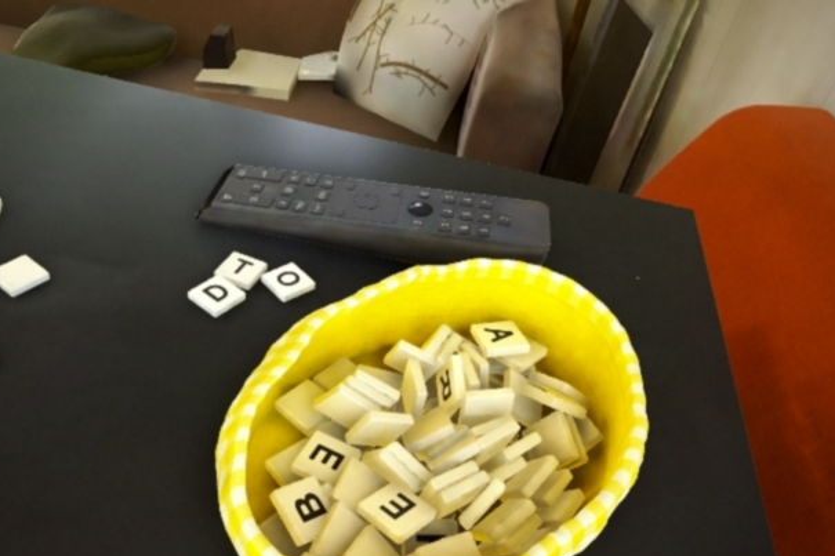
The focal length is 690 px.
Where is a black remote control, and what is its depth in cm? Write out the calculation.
Pixel: (469, 232)
Opposite edges: (205, 199), (550, 242)
Apparent size = √((550 − 205)² + (242 − 199)²) = 348 px
Actual size ≈ 17.3 cm
Distance from the camera = focal length × actual size ÷ apparent size = 690 × 17.3 ÷ 348 = 34.3 cm
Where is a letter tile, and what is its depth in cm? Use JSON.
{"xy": [461, 455], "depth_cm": 23.4}
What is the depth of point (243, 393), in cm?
22.5
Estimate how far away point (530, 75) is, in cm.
98.1
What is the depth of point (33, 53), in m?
1.394
